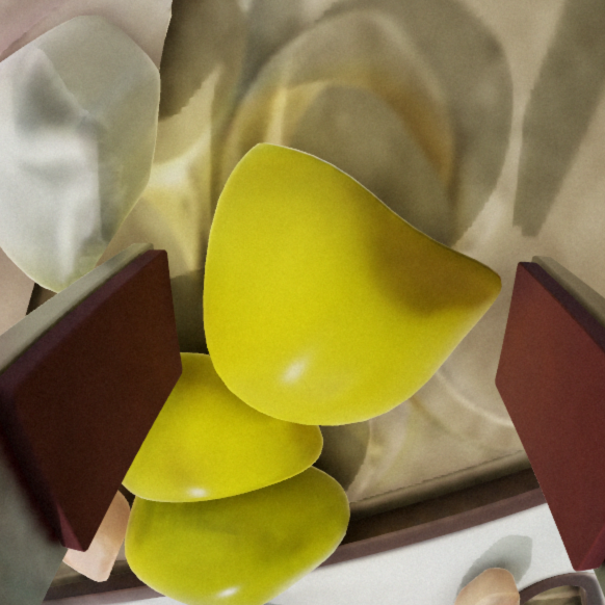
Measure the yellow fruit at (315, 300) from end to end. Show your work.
Actual size ≈ 3.9 cm
Opposite edges: (210, 232), (431, 376)
Size in pixels = √((431 − 210)² + (376 − 232)²) = 264 px
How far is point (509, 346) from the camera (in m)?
0.073
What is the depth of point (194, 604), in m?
0.093
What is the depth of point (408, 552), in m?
0.118
